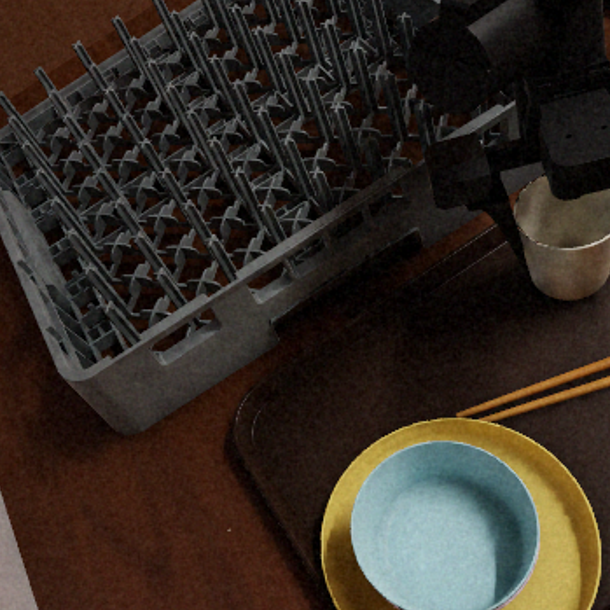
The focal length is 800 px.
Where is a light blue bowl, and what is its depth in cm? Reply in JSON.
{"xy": [453, 553], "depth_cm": 55.1}
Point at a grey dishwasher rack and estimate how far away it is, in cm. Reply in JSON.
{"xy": [207, 360], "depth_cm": 68.9}
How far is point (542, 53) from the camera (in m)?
0.47
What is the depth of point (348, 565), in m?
0.58
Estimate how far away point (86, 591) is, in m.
0.66
